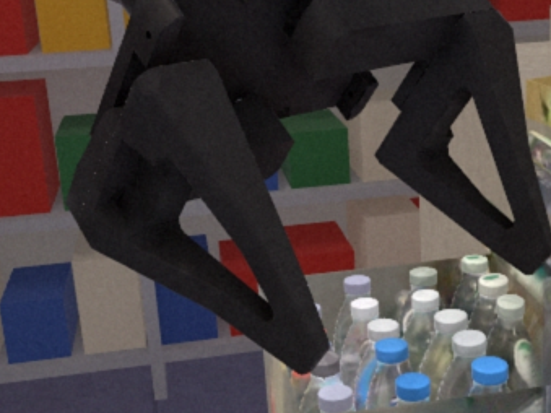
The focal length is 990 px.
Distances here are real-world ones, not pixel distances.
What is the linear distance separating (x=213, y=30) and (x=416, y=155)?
0.296ft

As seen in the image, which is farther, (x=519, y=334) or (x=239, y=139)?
(x=519, y=334)

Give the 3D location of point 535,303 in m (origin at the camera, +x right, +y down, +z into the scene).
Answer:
(0.274, 0.102, 1.026)

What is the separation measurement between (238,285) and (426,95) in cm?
10.4

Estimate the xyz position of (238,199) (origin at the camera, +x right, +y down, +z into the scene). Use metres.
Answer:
(-0.009, -0.002, 0.241)

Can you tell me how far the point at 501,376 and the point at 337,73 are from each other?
0.601 metres

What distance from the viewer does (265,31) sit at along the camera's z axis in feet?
0.974

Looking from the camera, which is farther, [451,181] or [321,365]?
[321,365]

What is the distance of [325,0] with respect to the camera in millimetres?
283

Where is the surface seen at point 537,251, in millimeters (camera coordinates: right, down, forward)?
(80, 14, 298)

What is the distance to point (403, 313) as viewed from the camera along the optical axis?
111.3cm

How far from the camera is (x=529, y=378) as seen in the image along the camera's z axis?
0.980 meters

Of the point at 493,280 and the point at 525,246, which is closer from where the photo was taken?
the point at 525,246

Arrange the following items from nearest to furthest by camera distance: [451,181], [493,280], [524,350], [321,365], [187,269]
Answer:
[187,269] → [451,181] → [321,365] → [524,350] → [493,280]

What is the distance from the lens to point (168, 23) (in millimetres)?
258

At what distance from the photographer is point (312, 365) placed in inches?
9.71

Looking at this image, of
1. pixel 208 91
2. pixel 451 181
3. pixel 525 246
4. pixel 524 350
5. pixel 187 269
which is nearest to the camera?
pixel 208 91

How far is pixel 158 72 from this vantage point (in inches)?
9.44

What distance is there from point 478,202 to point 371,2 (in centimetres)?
7.5

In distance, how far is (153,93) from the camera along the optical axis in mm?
237

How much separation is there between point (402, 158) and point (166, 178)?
0.358 feet

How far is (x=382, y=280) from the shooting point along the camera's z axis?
3.734ft

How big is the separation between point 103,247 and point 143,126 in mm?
49
